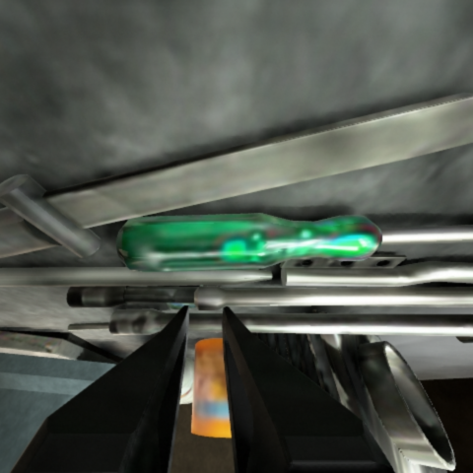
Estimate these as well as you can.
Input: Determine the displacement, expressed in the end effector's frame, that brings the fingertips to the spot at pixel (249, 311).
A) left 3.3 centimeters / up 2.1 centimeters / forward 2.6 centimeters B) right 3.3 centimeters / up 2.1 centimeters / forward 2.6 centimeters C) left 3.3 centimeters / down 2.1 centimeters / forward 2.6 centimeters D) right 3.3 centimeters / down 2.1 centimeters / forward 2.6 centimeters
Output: D)
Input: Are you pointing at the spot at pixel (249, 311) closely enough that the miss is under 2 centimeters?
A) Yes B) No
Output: B)
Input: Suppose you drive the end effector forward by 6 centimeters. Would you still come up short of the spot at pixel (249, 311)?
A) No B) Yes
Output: A)
